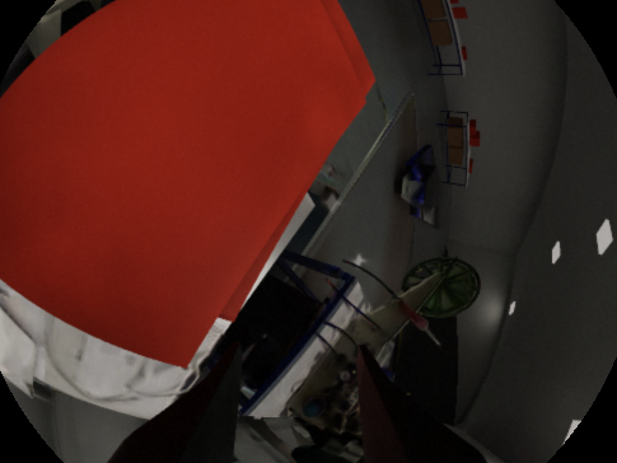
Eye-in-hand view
Am I right that the spot at pixel 162,215 is closer to the camera than the spot at pixel 122,126, or not?
No
In three-dimensional space, how far apart are the spot at pixel 162,215 and the spot at pixel 127,171? Measure in meters.
Approximately 0.037 m
whats closer to the camera the spot at pixel 249,159 or the spot at pixel 190,143
The spot at pixel 190,143
Between the spot at pixel 127,171 and the spot at pixel 205,214, how much farther out is the latter? Measure in meters.
Approximately 0.048 m
please estimate depth for the spot at pixel 177,246
Measure in meters.
Approximately 0.140 m
How far are the spot at pixel 190,143 and the spot at pixel 249,159 from each other? Measure in meters.
Approximately 0.051 m
dist the spot at pixel 177,246 to the spot at pixel 122,126? Measure in meters.
Approximately 0.086 m
